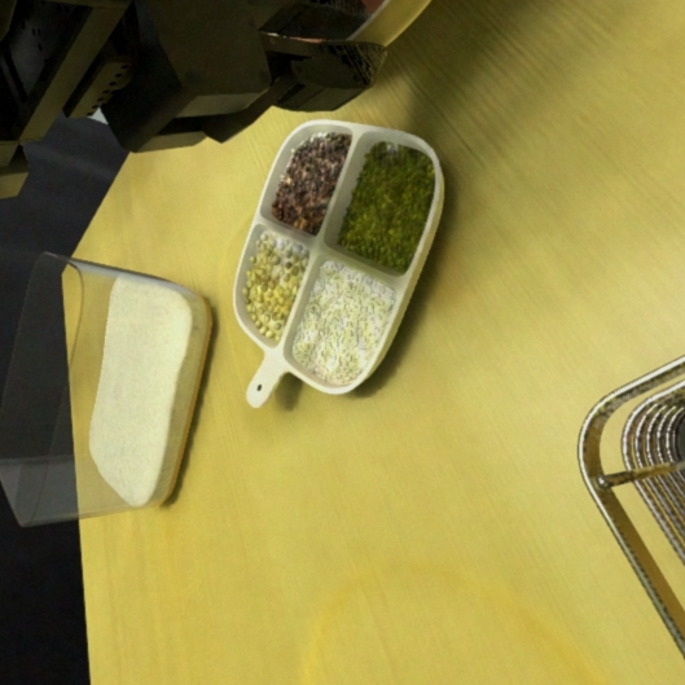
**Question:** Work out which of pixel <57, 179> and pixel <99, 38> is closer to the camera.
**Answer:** pixel <99, 38>

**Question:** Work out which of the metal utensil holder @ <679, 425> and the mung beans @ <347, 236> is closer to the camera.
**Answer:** metal utensil holder

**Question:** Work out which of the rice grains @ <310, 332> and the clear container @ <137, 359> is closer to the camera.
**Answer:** rice grains

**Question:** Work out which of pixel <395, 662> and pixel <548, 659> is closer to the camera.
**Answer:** pixel <548, 659>

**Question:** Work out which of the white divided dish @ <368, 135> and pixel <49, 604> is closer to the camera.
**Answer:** white divided dish @ <368, 135>

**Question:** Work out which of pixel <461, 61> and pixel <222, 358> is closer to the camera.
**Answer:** pixel <461, 61>

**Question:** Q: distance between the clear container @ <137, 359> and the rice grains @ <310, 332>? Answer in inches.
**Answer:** 5.9

